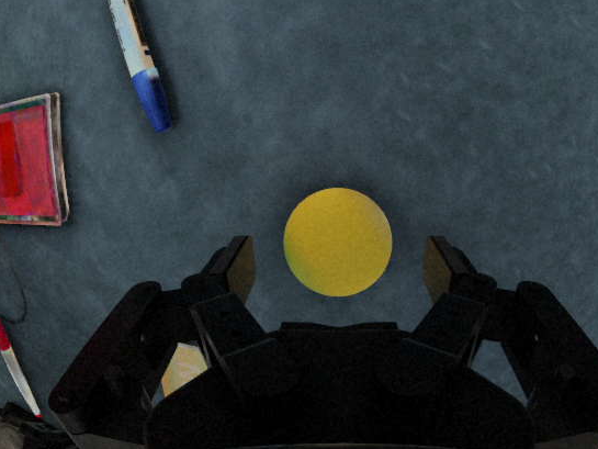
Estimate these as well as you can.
The gripper should point straight at the red flat case at (29, 143). How far must it move in each in-plane direction? I need it in millimeters. Number only. Use signs: + is right and down. Answer: -193, -66
The gripper should point straight at pixel (444, 220). How far must it move in each in-plane direction? I need it in millimeters. Number only. Use signs: + is right and down. Answer: +59, -2
The gripper should point straight at pixel (221, 105). How far must it move in each in-plane direction? I need it in millimeters. Number only. Count right and down as positive. Answer: -60, -66
How far does the TCP still need to travel forward to reach the level of the red flat case at (29, 143)? I need it in millimeters. Number only. Answer: 26
Does the TCP fall short of pixel (444, 220) after 70 millimeters along its heading? (Y/N) Answer: N.
